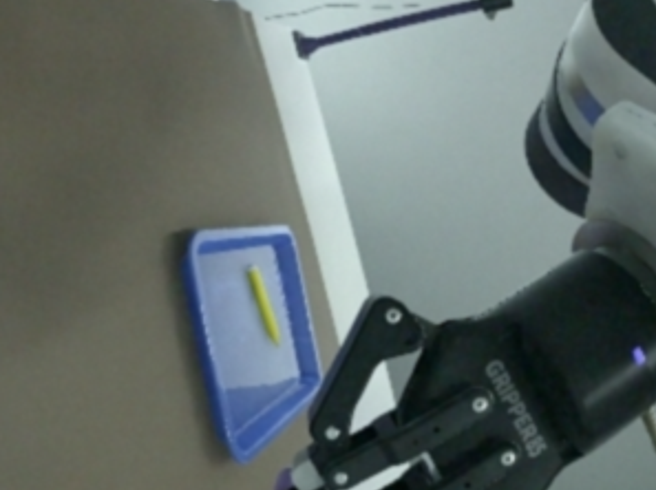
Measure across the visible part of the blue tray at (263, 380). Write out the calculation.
True size ≈ 26.3 cm
Edge pixels: (232, 227), (274, 437)
Size in the image = √((274 - 232)² + (437 - 227)²) = 214 px
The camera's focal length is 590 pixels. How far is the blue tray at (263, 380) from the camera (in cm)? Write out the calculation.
Distance = focal length × true size / size in the image = 590 × 26.3 / 214 = 72.5 cm
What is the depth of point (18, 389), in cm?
38.3
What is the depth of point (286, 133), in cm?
107.8
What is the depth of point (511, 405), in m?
0.206
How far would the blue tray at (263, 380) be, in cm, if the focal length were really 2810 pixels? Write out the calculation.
Distance = focal length × true size / size in the image = 2810 × 26.3 / 214 = 345.3 cm
